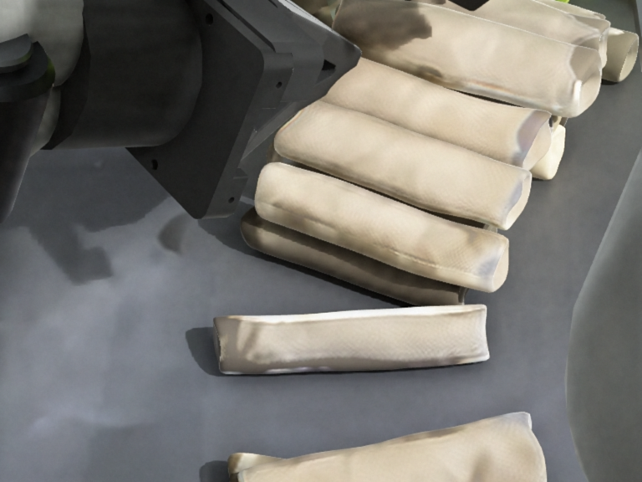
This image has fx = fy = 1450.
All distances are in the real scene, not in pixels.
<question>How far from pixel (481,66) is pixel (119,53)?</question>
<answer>About 16.1 cm.</answer>
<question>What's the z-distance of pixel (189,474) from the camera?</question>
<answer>Close to 51.0 cm.</answer>
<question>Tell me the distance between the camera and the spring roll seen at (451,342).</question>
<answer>Its depth is about 52.4 cm.</answer>
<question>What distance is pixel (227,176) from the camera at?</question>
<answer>That's 47.9 cm.</answer>
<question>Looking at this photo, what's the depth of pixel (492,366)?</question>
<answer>I'd say 53.7 cm.</answer>
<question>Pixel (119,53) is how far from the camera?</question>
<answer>The camera is 45.5 cm from pixel (119,53).</answer>
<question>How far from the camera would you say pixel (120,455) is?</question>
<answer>Looks like 51.6 cm.</answer>
